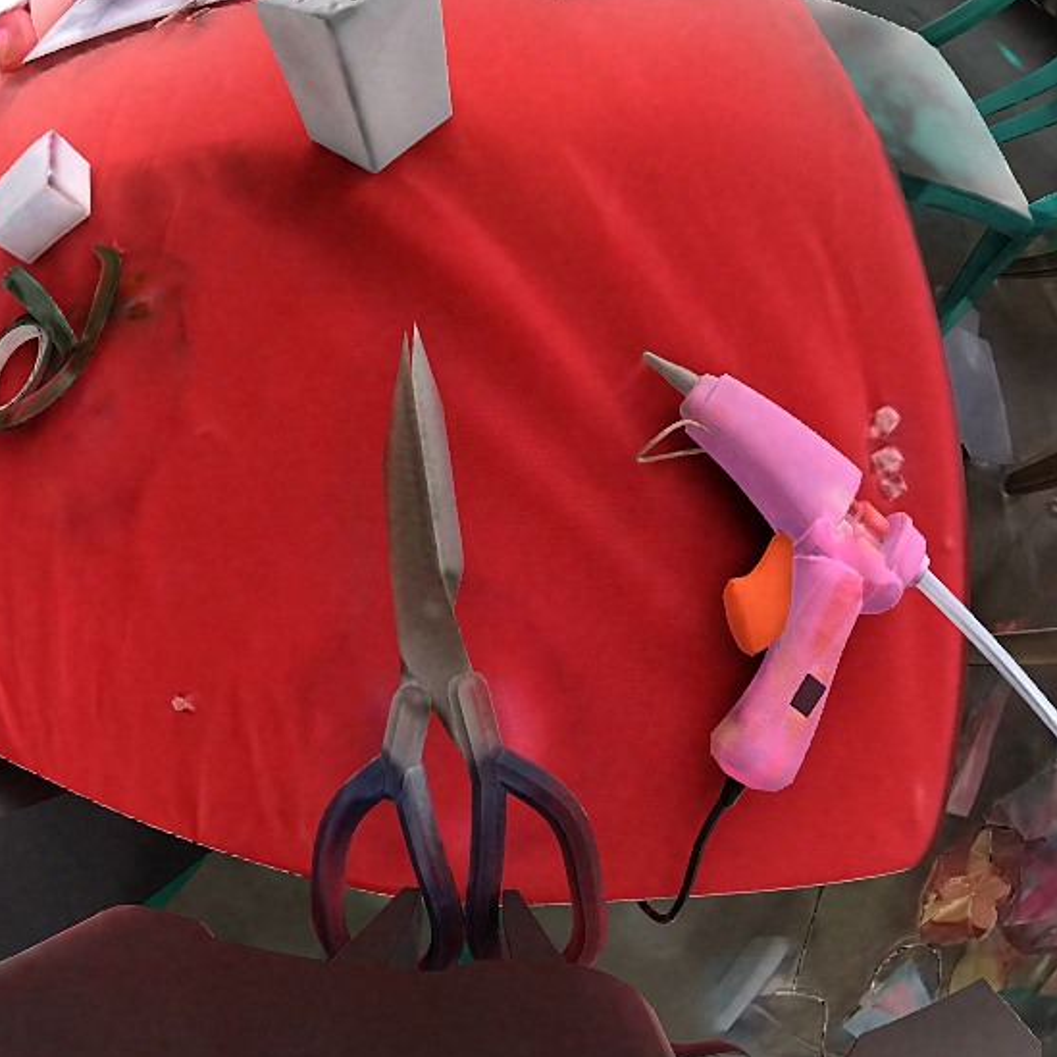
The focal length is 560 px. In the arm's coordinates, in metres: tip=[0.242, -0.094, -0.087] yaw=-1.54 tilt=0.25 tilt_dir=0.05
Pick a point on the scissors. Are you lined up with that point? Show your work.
Scissors: pixel (428, 567)
Going straight down, the gripper lands at: (457, 896)
Error right in the image ≈ -0.005 m
Error up in the image ≈ 0.086 m
Image right, in the arm's axes = (cos(yaw), sin(yaw)) = (cos(-1.54), sin(-1.54)) = (0.031, -1.000)
Image up, in the arm's axes = (-sin(yaw), cos(yaw)) = (1.000, 0.031)
Move = error right × image right + error up × image up = -0.005 × (0.031, -1.000) + 0.086 × (1.000, 0.031) = (0.086, 0.008) m
New position = tip + move = (0.242, -0.094) + (0.086, 0.008) = (0.328, -0.086) m
Distance to move = √(0.086² + 0.008²) = 0.086 m
Lined up (within 0.02 m)? 0.086 ≥ 0.02, so no
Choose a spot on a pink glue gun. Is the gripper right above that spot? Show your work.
Pink glue gun: pixel (819, 557)
Going straight down, the gripper lands at: (457, 896)
Error right in the image ≈ 0.111 m
Error up in the image ≈ 0.090 m
Image right, in the arm's axes = (cos(yaw), sin(yaw)) = (cos(-1.54), sin(-1.54)) = (0.031, -1.000)
Image up, in the arm's axes = (-sin(yaw), cos(yaw)) = (1.000, 0.031)
Move = error right × image right + error up × image up = 0.111 × (0.031, -1.000) + 0.090 × (1.000, 0.031) = (0.093, -0.108) m
New position = tip + move = (0.242, -0.094) + (0.093, -0.108) = (0.335, -0.202) m
Distance to move = √(0.093² + (-0.108)²) = 0.143 m
Lined up (within 0.02 m)? 0.143 ≥ 0.02, so no
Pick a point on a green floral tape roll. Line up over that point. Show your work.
Green floral tape roll: pixel (24, 328)
Going straight down, the gripper lands at: (457, 896)
Error right in the image ≈ -0.218 m
Error up in the image ≈ 0.196 m
Image right, in the arm's axes = (cos(yaw), sin(yaw)) = (cos(-1.54), sin(-1.54)) = (0.031, -1.000)
Image up, in the arm's axes = (-sin(yaw), cos(yaw)) = (1.000, 0.031)
Move = error right × image right + error up × image up = -0.218 × (0.031, -1.000) + 0.196 × (1.000, 0.031) = (0.189, 0.224) m
New position = tip + move = (0.242, -0.094) + (0.189, 0.224) = (0.431, 0.130) m
Distance to move = √(0.189² + 0.224²) = 0.293 m
Already lined up (within 0.02 m)? 0.293 ≥ 0.02, so no
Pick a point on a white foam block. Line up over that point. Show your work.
White foam block: pixel (355, 108)
Going straight down, the gripper lands at: (457, 896)
Error right in the image ≈ -0.044 m
Error up in the image ≈ 0.253 m
Image right, in the arm's axes = (cos(yaw), sin(yaw)) = (cos(-1.54), sin(-1.54)) = (0.031, -1.000)
Image up, in the arm's axes = (-sin(yaw), cos(yaw)) = (1.000, 0.031)
Move = error right × image right + error up × image up = -0.044 × (0.031, -1.000) + 0.253 × (1.000, 0.031) = (0.252, 0.052) m
New position = tip + move = (0.242, -0.094) + (0.252, 0.052) = (0.494, -0.042) m
Distance to move = √(0.252² + 0.052²) = 0.257 m
Already lined up (within 0.02 m)? 0.257 ≥ 0.02, so no
